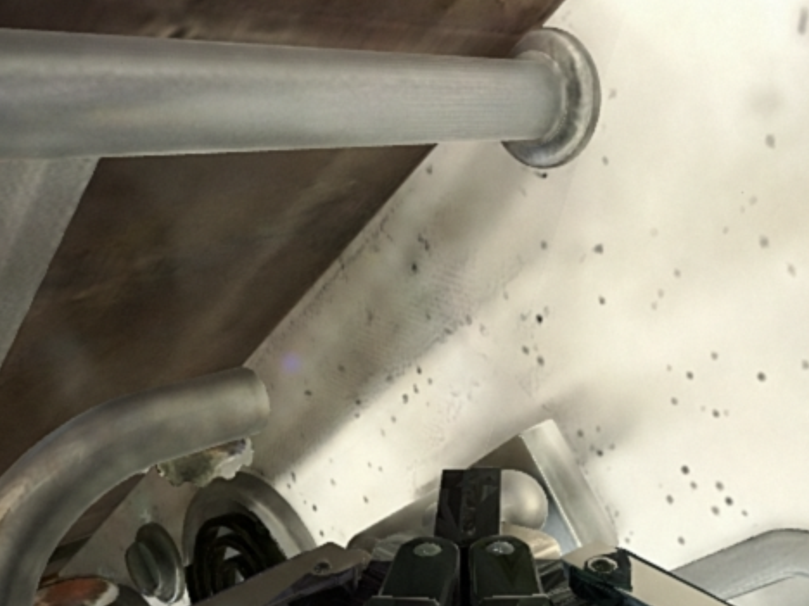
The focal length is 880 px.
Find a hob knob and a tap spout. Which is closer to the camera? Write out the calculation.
Hob knob: at (146, 558), depth ~ 54.8 cm
Tap spout: at (26, 492), depth ~ 18.8 cm
Compare the depths: 18.8 < 54.8
Closer: tap spout
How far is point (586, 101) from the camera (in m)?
0.277
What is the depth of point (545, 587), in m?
0.160
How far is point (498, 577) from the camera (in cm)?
15.3
